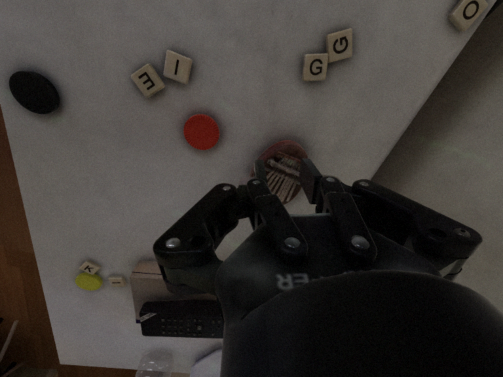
left-right and up-down from the tool axis to the black disc at pixel (x=26, y=91): left 20.4 centimeters, up 5.8 centimeters
the red disc at pixel (x=205, y=129) left-right offset from the jaws: left 6.5 centimeters
the red disc at pixel (x=205, y=129) offset from the fingertips along pointing direction: 3.6 centimeters
sideways move to pixel (x=298, y=38): right 1.4 centimeters
